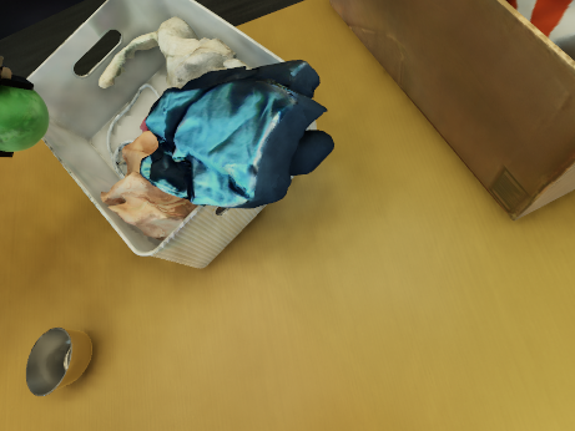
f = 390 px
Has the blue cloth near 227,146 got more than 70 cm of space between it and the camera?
No.
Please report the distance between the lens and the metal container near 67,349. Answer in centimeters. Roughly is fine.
~60 cm.
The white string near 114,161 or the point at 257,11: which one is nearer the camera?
The white string near 114,161.
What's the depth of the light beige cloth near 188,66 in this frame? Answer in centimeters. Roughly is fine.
~55 cm.
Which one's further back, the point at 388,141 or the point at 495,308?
The point at 388,141.
